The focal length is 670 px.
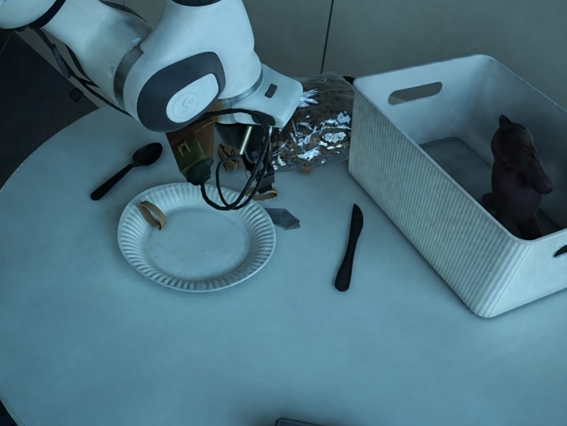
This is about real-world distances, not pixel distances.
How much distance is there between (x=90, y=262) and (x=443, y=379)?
48.5 cm

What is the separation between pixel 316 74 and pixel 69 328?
120.5 cm

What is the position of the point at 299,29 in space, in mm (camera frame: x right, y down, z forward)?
(45, -498, 1823)

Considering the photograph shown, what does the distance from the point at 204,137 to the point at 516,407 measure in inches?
19.70

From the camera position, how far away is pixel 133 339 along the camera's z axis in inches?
32.21

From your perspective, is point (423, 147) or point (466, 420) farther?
point (423, 147)

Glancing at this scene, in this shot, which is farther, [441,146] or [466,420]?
[441,146]

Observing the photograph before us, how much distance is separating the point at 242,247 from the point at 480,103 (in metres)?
0.504

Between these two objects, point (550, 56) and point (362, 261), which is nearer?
point (362, 261)

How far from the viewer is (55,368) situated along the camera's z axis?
30.50 inches

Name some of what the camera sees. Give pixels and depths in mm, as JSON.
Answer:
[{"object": "rubber band", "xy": [151, 206], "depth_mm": 949}, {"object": "black knife", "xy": [342, 275], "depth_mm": 933}, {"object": "black spoon", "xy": [156, 150], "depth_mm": 1087}]

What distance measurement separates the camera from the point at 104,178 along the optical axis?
3.395ft

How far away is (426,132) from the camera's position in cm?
117.0

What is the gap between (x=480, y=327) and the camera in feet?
2.931

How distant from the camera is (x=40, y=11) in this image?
571mm

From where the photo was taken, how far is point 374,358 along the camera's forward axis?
837 millimetres

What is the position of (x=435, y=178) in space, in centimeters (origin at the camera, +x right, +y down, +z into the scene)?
(20.2, -4.6, 89.2)

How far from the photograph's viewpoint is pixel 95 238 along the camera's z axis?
3.077 ft
